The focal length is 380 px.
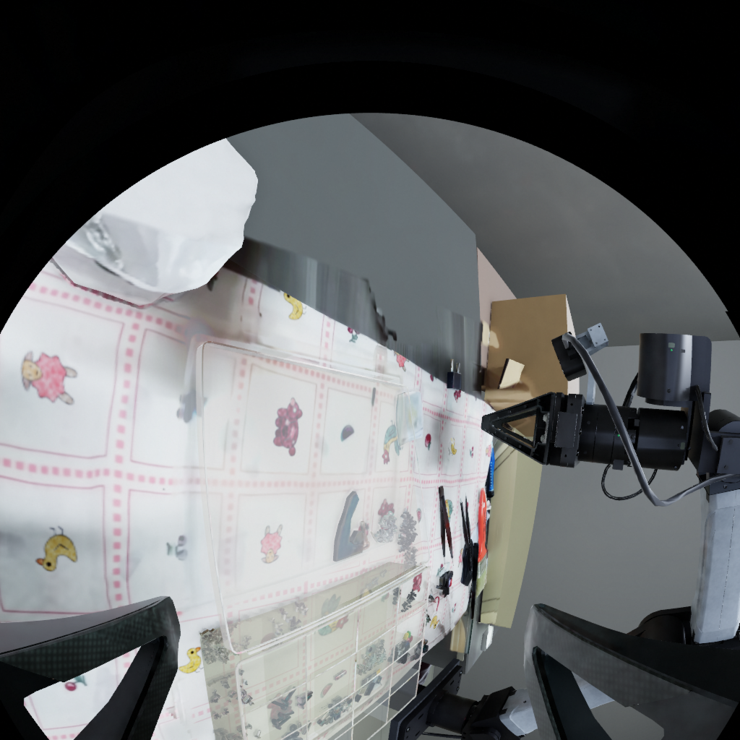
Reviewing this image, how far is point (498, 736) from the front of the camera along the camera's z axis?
0.334 metres

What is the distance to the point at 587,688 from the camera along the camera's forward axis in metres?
0.288

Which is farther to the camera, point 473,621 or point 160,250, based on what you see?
point 473,621

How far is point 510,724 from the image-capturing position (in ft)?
1.090

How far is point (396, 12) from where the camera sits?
14mm

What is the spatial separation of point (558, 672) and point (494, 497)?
0.606 m

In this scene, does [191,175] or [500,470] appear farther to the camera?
[500,470]

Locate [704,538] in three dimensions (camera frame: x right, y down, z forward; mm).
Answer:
(326, 164, 247)

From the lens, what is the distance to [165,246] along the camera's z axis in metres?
0.151

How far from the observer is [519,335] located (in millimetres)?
603

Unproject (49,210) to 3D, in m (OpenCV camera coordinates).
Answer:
(-0.015, -0.007, 0.012)

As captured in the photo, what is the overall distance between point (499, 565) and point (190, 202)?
2.482 feet

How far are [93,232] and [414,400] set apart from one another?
0.329m

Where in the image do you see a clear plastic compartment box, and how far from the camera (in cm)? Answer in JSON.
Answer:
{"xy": [336, 526], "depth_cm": 25.7}

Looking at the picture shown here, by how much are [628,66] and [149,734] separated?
0.133 meters

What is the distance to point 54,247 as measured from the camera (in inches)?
0.46

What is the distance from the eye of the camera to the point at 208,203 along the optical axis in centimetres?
16.6
